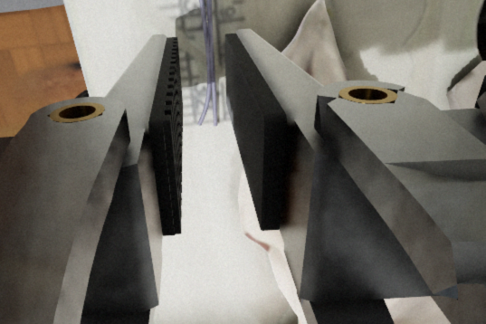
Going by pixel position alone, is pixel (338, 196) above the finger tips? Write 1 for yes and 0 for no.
0.

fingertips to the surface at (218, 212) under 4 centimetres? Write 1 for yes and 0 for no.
0

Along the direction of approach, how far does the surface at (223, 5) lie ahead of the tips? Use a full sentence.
Along the gripper's pointing direction, the surface at (223, 5) lies ahead of the fingertips by 16 millimetres.

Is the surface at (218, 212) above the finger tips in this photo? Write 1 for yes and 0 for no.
0.

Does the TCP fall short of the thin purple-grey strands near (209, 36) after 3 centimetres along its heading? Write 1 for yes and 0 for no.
0

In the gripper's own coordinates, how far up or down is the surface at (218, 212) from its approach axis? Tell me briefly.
It's 61 millimetres down in the gripper's frame.

